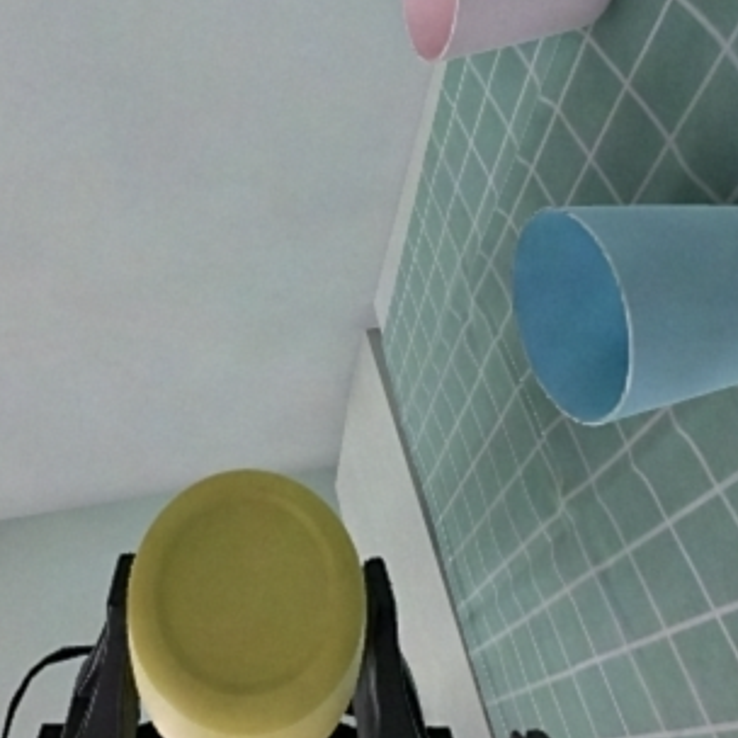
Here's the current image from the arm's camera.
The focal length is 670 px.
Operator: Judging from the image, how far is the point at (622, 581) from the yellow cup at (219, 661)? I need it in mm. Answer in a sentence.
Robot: I'd say 315 mm.
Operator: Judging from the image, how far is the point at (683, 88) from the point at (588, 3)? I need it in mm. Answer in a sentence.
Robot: I'd say 60 mm.
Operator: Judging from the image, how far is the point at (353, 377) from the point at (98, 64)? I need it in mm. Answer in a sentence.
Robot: I'd say 703 mm.
